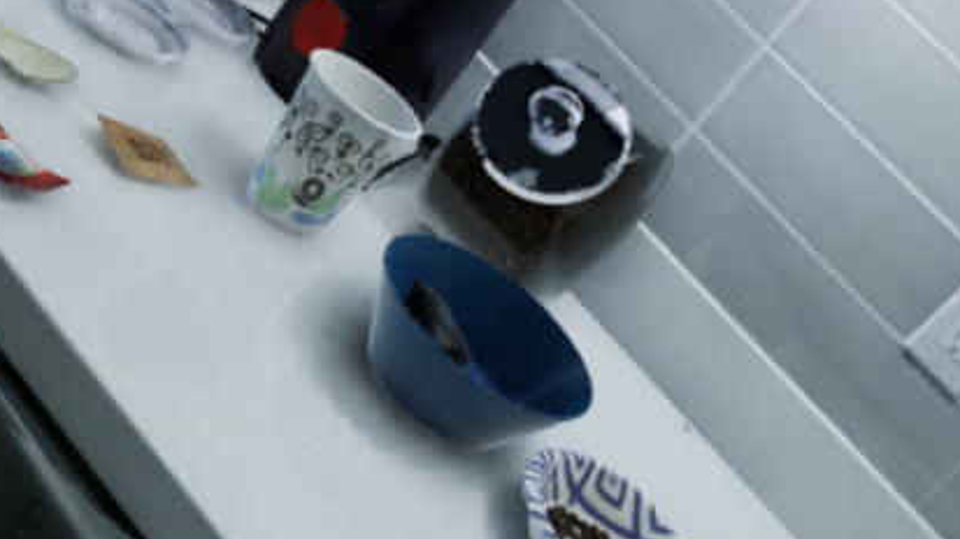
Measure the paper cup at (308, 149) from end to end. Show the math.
Physical span ~ 13.2 cm
Edges: (251, 207), (379, 79)
Span in pixels = sqrt((379 - 251)**2 + (207 - 79)**2) = 181 px
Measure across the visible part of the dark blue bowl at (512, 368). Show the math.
Physical span ~ 14.5 cm
Edges: (381, 267), (543, 429)
Span in pixels = sqrt((543 - 381)**2 + (429 - 267)**2) = 229 px
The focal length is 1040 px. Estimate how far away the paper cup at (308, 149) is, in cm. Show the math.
Depth = focal length * physical span / span in pixels = 1040 * 13.2 / 181 = 75.8 cm
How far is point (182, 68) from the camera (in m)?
0.826
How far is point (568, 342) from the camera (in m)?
0.785
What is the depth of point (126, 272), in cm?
59.2
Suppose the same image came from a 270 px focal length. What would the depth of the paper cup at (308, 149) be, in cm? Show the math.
Depth = focal length * physical span / span in pixels = 270 * 13.2 / 181 = 19.7 cm
